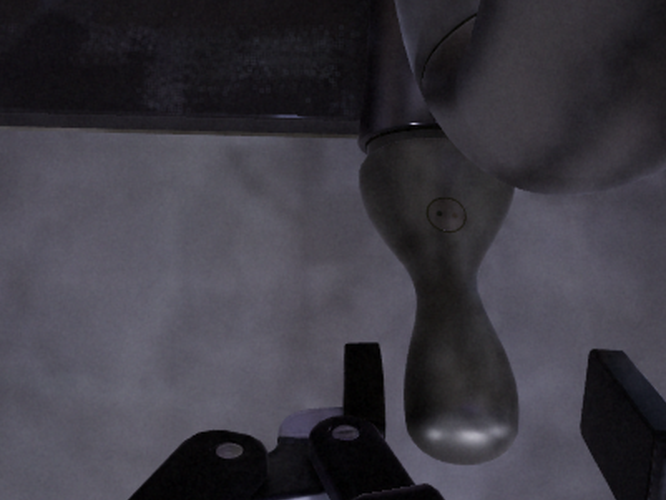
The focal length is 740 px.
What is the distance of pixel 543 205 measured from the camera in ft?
1.103

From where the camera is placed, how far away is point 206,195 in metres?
0.337

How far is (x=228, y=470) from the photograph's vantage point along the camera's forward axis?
0.109 meters

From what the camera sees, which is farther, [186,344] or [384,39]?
[186,344]

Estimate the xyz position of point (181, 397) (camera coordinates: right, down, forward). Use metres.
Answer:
(-0.066, 0.064, 0.323)

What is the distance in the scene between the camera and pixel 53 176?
0.339 meters

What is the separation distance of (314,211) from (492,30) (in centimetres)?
26.0

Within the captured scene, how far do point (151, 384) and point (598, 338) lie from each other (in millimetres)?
197

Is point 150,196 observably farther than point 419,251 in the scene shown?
Yes

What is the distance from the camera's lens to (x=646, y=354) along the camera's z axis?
32.5 centimetres

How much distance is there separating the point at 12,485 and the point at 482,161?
284 mm

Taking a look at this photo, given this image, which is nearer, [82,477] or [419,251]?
[419,251]

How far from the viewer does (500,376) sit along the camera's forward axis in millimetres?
162

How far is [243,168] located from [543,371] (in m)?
0.162

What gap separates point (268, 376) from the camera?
0.324 meters

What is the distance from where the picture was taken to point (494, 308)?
329 mm

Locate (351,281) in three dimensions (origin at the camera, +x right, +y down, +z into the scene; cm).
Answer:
(0.8, 1.4, 33.1)

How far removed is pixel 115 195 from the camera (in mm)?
338

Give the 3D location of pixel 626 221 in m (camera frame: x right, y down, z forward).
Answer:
(0.134, -0.013, 0.335)

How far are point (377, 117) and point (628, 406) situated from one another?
12.0cm

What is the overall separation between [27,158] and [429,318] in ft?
0.787

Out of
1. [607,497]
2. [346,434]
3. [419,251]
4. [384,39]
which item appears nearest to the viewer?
[346,434]

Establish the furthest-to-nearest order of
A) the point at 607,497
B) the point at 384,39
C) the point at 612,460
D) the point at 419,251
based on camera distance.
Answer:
the point at 607,497, the point at 384,39, the point at 419,251, the point at 612,460
